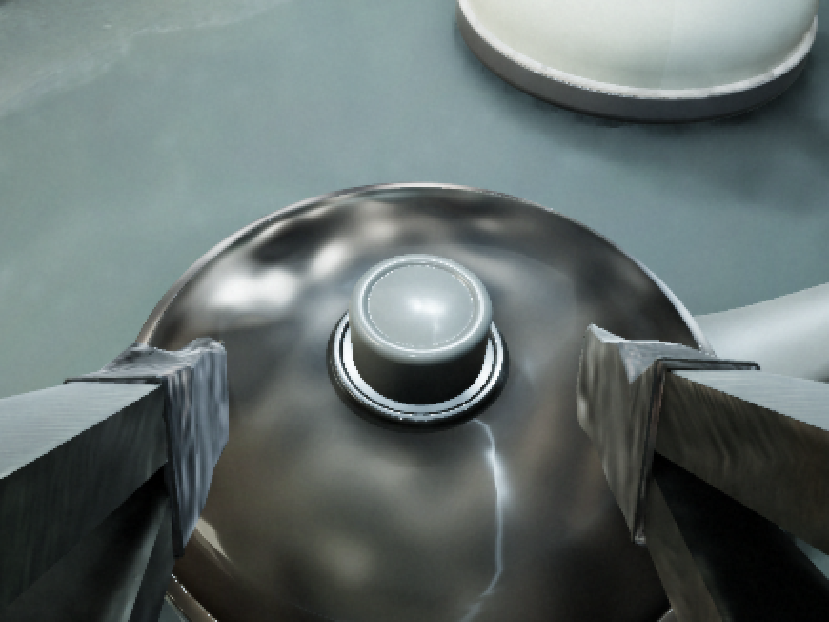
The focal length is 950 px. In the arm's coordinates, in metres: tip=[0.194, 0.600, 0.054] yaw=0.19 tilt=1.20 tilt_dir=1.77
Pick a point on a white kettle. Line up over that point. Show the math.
White kettle: pixel (658, 12)
Where the gripper would land: (397, 480)
Gap right in the image ~ 0.083 m
Gap up in the image ~ 0.159 m
Image right, in the arm's axes = (cos(yaw), sin(yaw)) = (cos(0.19), sin(0.19)) = (0.982, 0.189)
Image up, in the arm's axes = (-sin(yaw), cos(yaw)) = (-0.189, 0.982)
Move = gap right * image right + gap up * image up = 0.083 * (0.982, 0.189) + 0.159 * (-0.189, 0.982) = (0.051, 0.172) m
Goal = tip + move = (0.194, 0.600) + (0.051, 0.172) = (0.245, 0.772) m
Length of the move = sqrt(0.051**2 + 0.172**2) = 0.179 m
Already lined up (within 0.02 m)? 0.179 >= 0.02, so no
